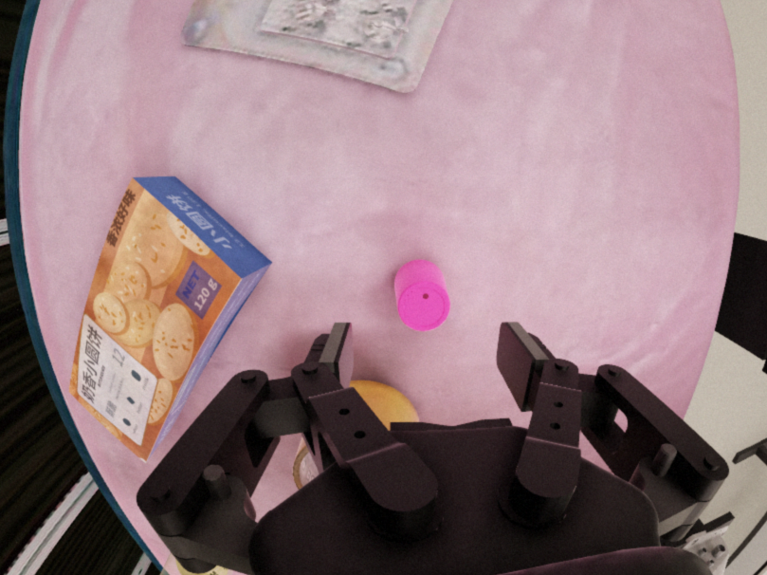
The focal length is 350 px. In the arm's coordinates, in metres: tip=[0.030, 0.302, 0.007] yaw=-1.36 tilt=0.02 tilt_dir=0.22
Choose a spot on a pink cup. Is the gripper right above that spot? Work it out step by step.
Pink cup: pixel (426, 309)
Spot straight below the gripper: (421, 317)
Gap right in the image ≈ 0.002 m
Gap up in the image ≈ 0.004 m
Image right, in the arm's axes = (cos(yaw), sin(yaw)) = (cos(-1.36), sin(-1.36)) = (0.209, -0.978)
Image up, in the arm's axes = (-sin(yaw), cos(yaw)) = (0.978, 0.209)
Move = gap right * image right + gap up * image up = 0.002 * (0.209, -0.978) + 0.004 * (0.978, 0.209) = (0.004, -0.001) m
Target = tip + move = (0.030, 0.302) + (0.004, -0.001) = (0.034, 0.301) m
Distance to move = sqrt(0.004^2 + (-0.001)^2) = 0.004 m
Lined up (within 0.02 m)? 0.004 < 0.02, so yes
